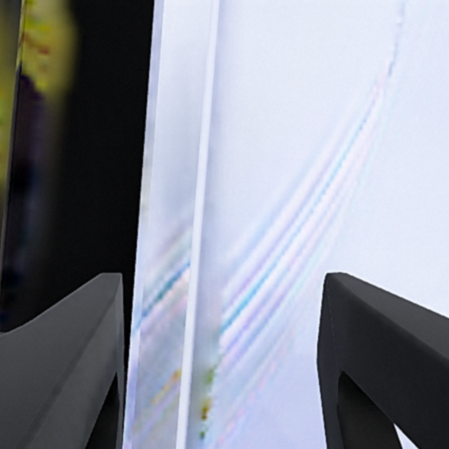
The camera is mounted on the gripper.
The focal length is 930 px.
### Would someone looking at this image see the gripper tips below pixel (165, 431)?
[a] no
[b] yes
a

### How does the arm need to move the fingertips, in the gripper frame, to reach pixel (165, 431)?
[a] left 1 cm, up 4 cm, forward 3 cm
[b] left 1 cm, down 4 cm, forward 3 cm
b

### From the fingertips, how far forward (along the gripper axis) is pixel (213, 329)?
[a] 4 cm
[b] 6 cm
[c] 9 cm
b

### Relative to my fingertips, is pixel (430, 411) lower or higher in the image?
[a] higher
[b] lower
b

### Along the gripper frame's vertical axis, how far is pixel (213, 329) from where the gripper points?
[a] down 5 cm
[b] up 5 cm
a

